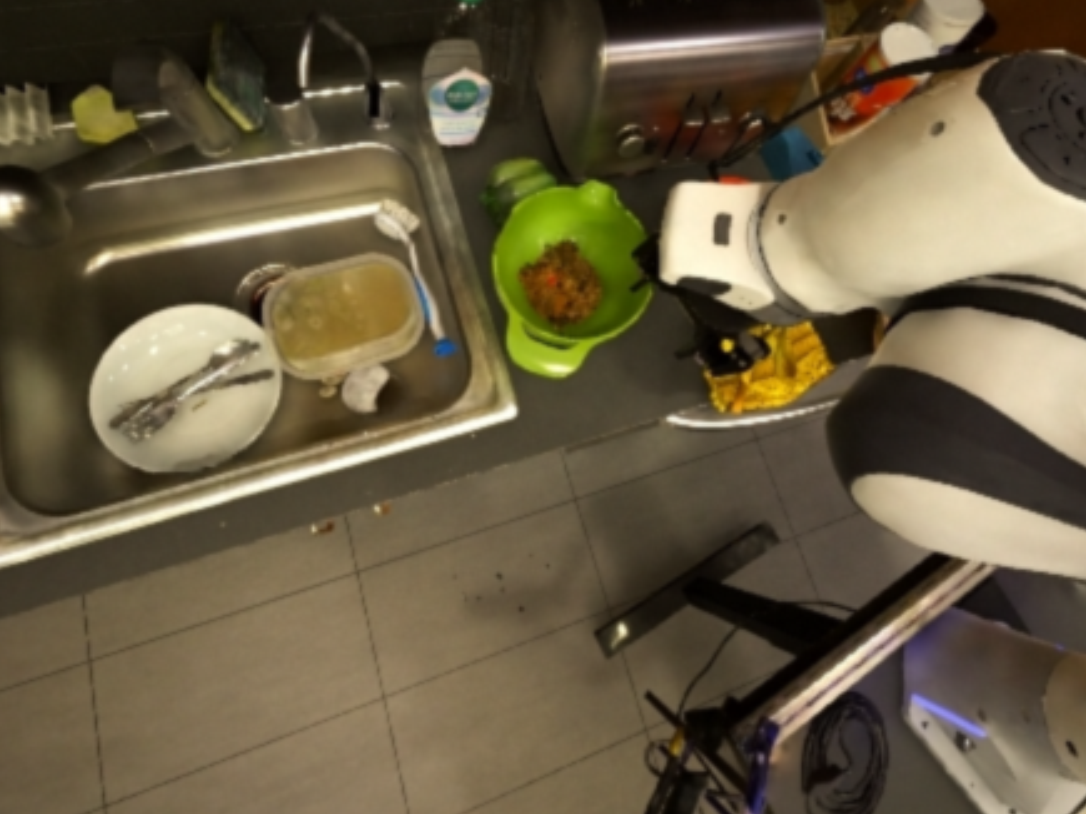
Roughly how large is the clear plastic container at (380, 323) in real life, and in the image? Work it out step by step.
Physical span ≈ 20.2 cm
Edge pixels: (265, 335), (418, 296)
Span in pixels = √((418 − 265)² + (335 − 296)²) = 158 px
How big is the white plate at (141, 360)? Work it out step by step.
Physical span ≈ 22.0 cm
Edge pixels: (149, 314), (219, 464)
Span in pixels = √((219 − 149)² + (464 − 314)²) = 166 px
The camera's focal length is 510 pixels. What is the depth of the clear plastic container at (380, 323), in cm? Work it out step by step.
Distance from the camera = focal length × physical span ÷ span in pixels = 510 × 20.2 ÷ 158 = 65.2 cm
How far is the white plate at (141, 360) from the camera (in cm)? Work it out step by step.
Distance from the camera = focal length × physical span ÷ span in pixels = 510 × 22.0 ÷ 166 = 67.6 cm
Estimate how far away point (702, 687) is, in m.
1.356
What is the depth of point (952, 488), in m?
0.205
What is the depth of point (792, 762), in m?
0.557
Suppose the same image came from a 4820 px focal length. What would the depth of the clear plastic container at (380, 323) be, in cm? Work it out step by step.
Distance from the camera = focal length × physical span ÷ span in pixels = 4820 × 20.2 ÷ 158 = 616.2 cm
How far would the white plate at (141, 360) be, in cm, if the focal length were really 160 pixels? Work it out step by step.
Distance from the camera = focal length × physical span ÷ span in pixels = 160 × 22.0 ÷ 166 = 21.2 cm
